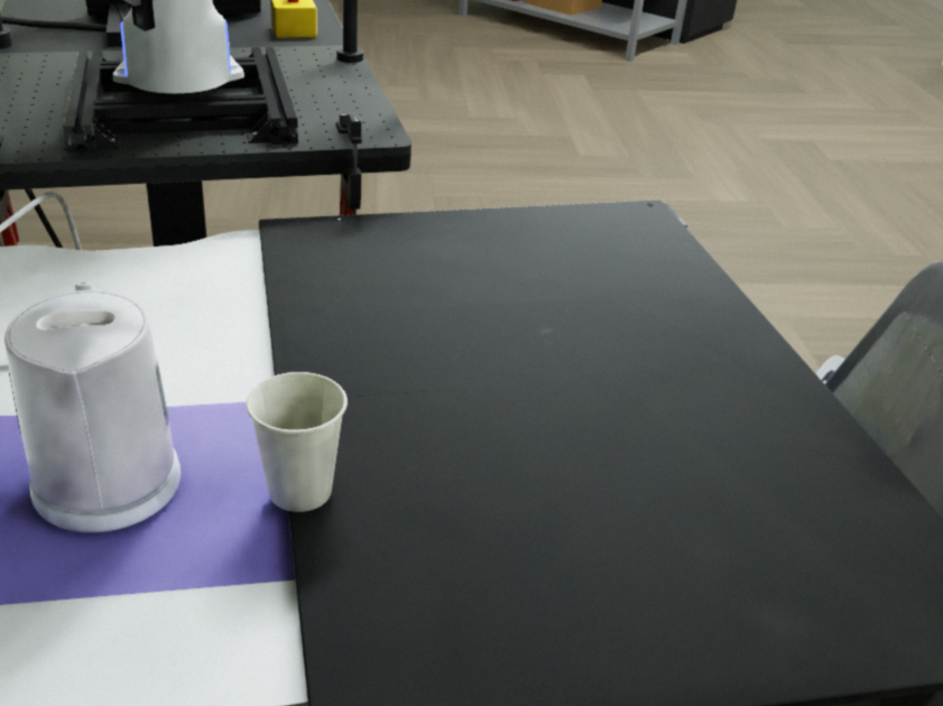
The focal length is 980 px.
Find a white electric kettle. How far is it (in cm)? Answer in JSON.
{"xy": [80, 367], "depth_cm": 79.2}
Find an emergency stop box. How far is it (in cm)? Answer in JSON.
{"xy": [297, 22], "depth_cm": 183.9}
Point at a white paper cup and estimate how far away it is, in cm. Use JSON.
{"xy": [290, 424], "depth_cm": 92.4}
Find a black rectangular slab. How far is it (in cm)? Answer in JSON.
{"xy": [583, 383], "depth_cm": 108.4}
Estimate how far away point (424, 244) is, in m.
1.34
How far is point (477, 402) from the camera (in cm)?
105.0
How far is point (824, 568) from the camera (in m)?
0.86
